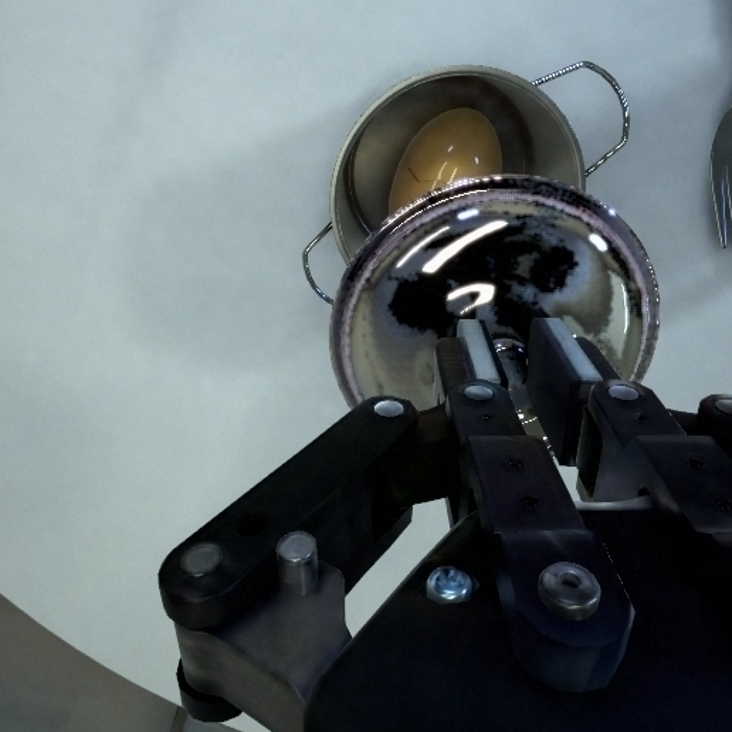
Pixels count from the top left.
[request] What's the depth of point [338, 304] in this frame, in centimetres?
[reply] 18.0 centimetres
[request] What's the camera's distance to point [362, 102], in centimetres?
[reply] 28.6 centimetres
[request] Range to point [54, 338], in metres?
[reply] 0.337 metres
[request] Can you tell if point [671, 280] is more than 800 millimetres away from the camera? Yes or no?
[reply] no
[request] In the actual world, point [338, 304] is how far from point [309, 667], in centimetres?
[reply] 11.6 centimetres
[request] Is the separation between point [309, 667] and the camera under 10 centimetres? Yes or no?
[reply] yes
